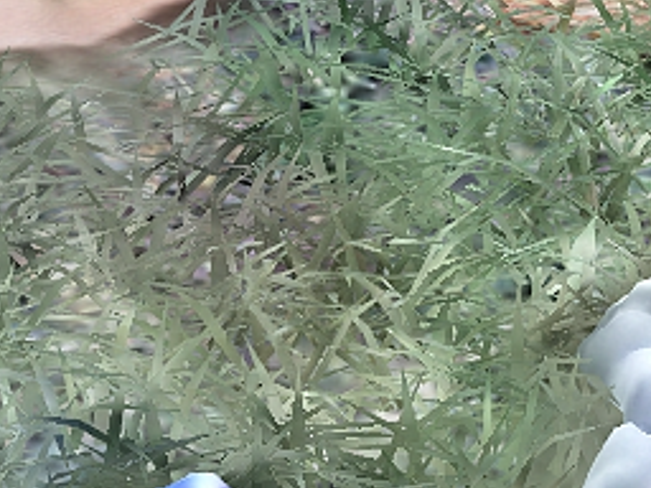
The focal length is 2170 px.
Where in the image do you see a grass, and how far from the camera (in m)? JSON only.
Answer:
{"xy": [308, 324], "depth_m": 0.446}

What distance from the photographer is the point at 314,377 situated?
1.441 feet

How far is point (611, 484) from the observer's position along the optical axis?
381 mm

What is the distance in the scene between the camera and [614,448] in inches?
15.30

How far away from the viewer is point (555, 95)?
50.7cm

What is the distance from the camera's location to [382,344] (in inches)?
17.69

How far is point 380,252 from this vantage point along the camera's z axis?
456 mm

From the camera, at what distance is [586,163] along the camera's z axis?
0.490 m
